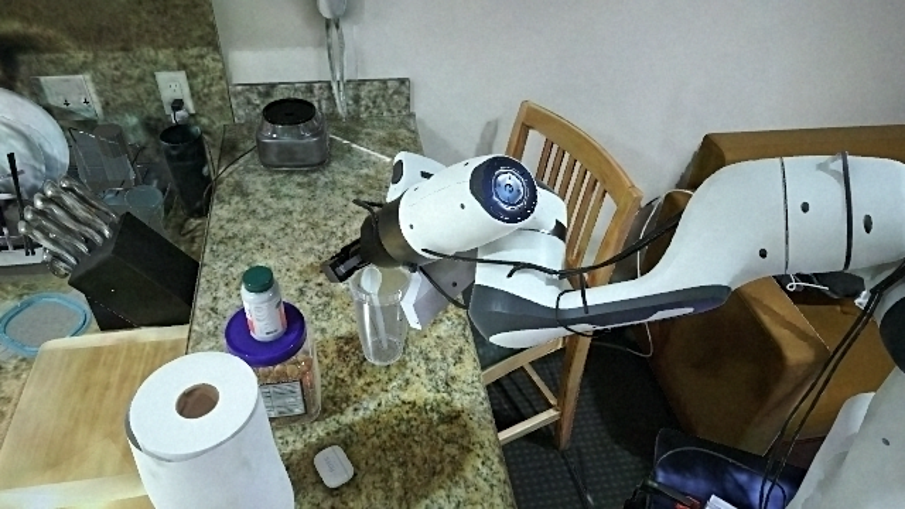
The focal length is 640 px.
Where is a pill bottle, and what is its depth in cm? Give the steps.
Position in the image: (269, 311)
Endpoints: (246, 315), (284, 307)
Size in pixels = sqrt((284 - 246)^2 + (315 - 307)^2) = 39 px
Real size ≈ 5.1 cm
Distance = focal length * real size / size in pixels = 640 * 5.1 / 39 = 83.7 cm
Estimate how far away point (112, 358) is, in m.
1.181
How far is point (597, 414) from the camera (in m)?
2.191
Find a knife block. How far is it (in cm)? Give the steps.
Position in the image: (123, 260)
Endpoints: (84, 295), (139, 220)
Size in pixels = sqrt((139 - 84)^2 + (295 - 220)^2) = 93 px
Real size ≈ 16.7 cm
Distance = focal length * real size / size in pixels = 640 * 16.7 / 93 = 114.9 cm
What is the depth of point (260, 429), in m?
0.714
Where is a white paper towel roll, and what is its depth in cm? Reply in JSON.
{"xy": [174, 440], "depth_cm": 65.0}
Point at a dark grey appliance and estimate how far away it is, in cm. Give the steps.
Position in the image: (301, 132)
Endpoints: (254, 133), (329, 133)
Size in pixels = 329 - 254 = 75 px
Real size ≈ 17.1 cm
Distance = focal length * real size / size in pixels = 640 * 17.1 / 75 = 145.9 cm
